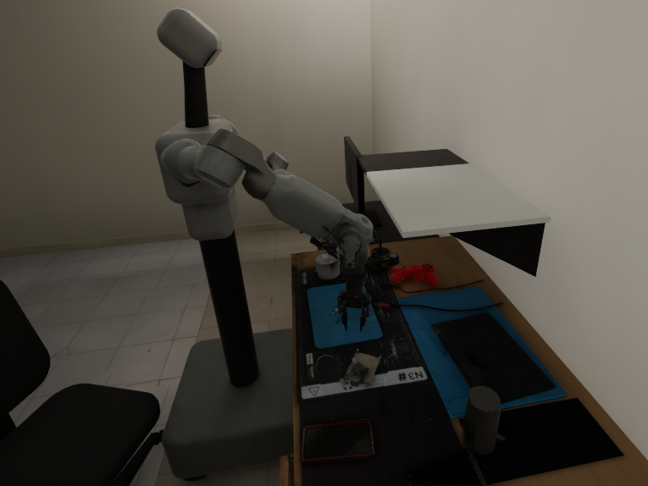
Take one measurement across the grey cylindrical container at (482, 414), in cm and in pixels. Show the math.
Physical size ≈ 13.9 cm
Edge pixels: (478, 454), (485, 386)
Apparent size = √((485 - 478)² + (454 - 386)²) = 68 px
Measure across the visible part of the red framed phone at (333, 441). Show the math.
Physical size ≈ 15.1 cm
Edge pixels: (302, 444), (372, 438)
Apparent size = √((372 - 302)² + (444 - 438)²) = 70 px
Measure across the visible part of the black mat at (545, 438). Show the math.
Physical size ≈ 14.8 cm
Edge pixels: (538, 404), (552, 470)
Apparent size = √((552 - 538)² + (470 - 404)²) = 67 px
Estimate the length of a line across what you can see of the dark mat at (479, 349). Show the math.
Physical size ≈ 29.3 cm
Edge pixels: (452, 320), (523, 397)
Apparent size = √((523 - 452)² + (397 - 320)²) = 105 px
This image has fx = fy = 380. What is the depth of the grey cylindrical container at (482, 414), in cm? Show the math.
Depth = focal length · physical size / apparent size = 380 · 13.9 / 68 = 77.7 cm
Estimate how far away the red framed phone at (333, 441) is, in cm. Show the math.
Depth = focal length · physical size / apparent size = 380 · 15.1 / 70 = 82.0 cm
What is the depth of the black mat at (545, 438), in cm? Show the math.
Depth = focal length · physical size / apparent size = 380 · 14.8 / 67 = 83.9 cm
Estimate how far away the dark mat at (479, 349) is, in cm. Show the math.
Depth = focal length · physical size / apparent size = 380 · 29.3 / 105 = 106.0 cm
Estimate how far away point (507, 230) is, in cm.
105.6
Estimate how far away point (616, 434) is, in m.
0.825
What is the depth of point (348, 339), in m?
1.109
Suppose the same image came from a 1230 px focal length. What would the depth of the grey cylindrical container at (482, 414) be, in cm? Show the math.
Depth = focal length · physical size / apparent size = 1230 · 13.9 / 68 = 251.4 cm
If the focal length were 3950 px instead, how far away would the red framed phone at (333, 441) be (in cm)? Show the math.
Depth = focal length · physical size / apparent size = 3950 · 15.1 / 70 = 852.1 cm
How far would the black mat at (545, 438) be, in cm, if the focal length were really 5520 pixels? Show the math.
Depth = focal length · physical size / apparent size = 5520 · 14.8 / 67 = 1219.3 cm
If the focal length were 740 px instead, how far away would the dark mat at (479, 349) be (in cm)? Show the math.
Depth = focal length · physical size / apparent size = 740 · 29.3 / 105 = 206.5 cm
